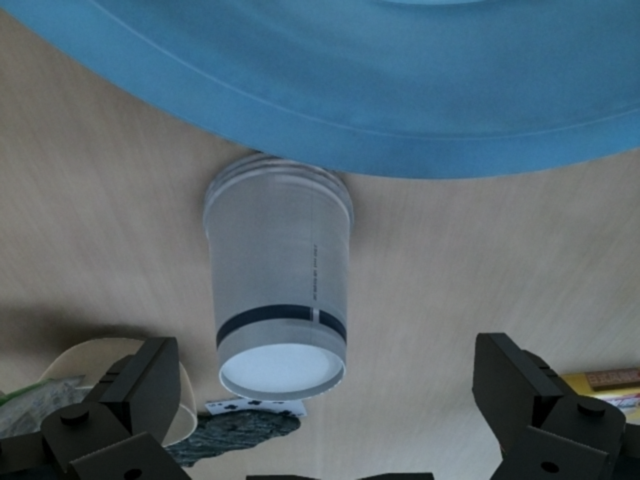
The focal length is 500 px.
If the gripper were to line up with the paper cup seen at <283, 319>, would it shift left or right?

Left

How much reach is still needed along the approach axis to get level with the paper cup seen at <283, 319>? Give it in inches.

1.8 in

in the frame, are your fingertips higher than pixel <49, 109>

No

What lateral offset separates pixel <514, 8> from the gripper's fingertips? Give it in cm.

Right: 5.7 cm

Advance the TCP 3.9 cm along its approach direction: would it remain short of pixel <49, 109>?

Yes

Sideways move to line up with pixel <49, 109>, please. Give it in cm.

Left: 11.9 cm

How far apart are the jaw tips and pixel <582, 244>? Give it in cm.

23.9 cm

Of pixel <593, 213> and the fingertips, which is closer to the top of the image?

Pixel <593, 213>

